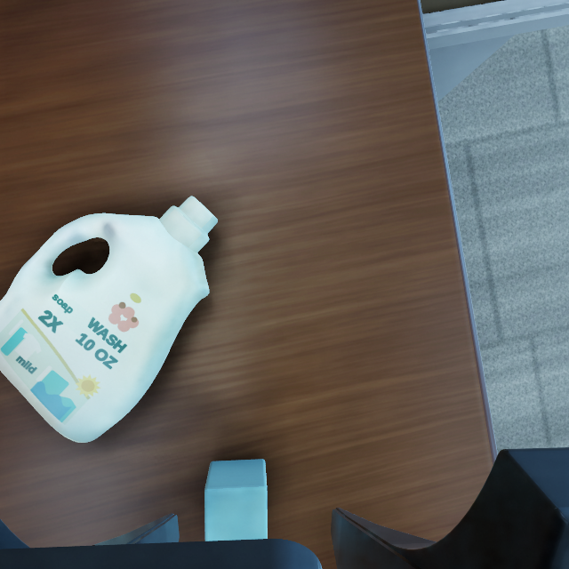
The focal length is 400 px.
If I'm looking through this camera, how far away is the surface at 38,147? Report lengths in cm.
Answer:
I'd say 16.1cm.
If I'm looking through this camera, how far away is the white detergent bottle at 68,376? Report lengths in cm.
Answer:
I'd say 13.6cm.
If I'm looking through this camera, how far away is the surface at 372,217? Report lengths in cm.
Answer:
I'd say 17.4cm.
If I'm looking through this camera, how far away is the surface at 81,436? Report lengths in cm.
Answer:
I'd say 14.2cm.
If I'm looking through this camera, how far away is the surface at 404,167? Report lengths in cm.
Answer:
I'd say 17.4cm.
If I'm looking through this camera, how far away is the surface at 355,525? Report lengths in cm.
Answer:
I'd say 11.1cm.
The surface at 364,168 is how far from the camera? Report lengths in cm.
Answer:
I'd say 17.2cm.
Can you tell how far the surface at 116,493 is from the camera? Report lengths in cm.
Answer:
Depth: 17.0cm.
